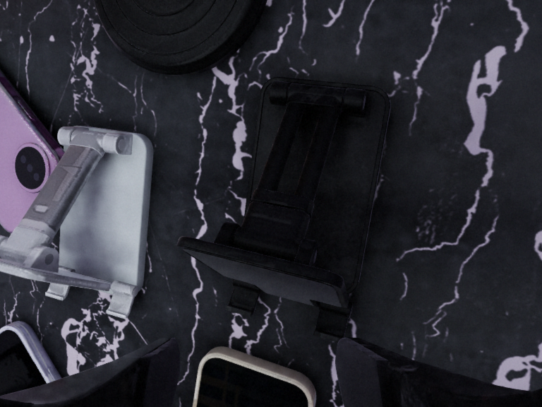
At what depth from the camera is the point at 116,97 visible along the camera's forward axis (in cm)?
28.2

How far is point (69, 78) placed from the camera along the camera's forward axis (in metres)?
0.291

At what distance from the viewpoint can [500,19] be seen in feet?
0.698

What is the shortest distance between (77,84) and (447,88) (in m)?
0.233

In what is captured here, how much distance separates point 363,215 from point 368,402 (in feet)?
0.464

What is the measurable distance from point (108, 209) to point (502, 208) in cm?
23.3

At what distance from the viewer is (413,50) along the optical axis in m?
0.226

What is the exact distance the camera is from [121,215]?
28.1 cm

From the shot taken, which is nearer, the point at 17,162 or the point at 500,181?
the point at 500,181

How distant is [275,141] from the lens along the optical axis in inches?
8.11

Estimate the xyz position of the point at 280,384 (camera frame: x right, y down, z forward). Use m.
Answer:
(0.006, 0.108, 0.260)

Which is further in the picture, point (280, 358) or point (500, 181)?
point (280, 358)

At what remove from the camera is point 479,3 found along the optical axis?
0.214 metres

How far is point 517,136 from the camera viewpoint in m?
0.217

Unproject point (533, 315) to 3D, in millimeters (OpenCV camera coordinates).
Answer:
(134, 57, 225)

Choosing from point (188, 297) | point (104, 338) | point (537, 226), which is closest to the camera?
point (537, 226)

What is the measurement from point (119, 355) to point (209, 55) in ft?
0.713
